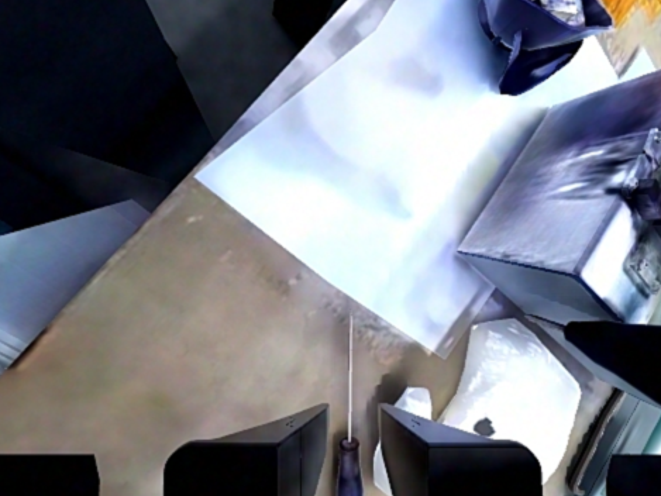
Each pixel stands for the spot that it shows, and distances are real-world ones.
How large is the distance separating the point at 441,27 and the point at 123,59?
26.9 cm

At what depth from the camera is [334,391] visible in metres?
0.187

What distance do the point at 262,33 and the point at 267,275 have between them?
3.025 ft

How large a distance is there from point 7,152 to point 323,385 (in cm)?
96.4

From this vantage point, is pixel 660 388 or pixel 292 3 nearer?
pixel 660 388

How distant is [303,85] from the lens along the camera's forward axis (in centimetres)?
16.0

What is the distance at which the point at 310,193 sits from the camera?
16.8 centimetres

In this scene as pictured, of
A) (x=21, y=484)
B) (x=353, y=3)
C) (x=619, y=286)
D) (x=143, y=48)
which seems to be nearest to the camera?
(x=21, y=484)

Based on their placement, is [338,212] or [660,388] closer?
[660,388]

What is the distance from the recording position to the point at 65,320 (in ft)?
0.489

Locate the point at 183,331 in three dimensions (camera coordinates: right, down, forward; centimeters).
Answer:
(-7.1, 4.1, 16.2)

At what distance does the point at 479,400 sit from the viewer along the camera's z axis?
197 millimetres

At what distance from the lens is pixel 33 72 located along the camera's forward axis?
219 mm

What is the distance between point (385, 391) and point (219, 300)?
0.381 ft

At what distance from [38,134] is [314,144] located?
257 millimetres

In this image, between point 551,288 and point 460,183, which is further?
point 460,183

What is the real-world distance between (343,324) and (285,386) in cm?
4.6

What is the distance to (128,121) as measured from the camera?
36.9 centimetres

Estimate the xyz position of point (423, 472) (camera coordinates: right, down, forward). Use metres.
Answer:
(0.025, 0.059, 0.082)

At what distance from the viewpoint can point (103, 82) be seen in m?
0.281

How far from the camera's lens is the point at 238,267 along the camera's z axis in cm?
16.4

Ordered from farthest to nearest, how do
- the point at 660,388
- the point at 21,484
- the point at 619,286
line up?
1. the point at 619,286
2. the point at 660,388
3. the point at 21,484

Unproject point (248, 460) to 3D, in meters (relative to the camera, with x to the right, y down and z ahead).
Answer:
(-0.020, 0.053, 0.082)
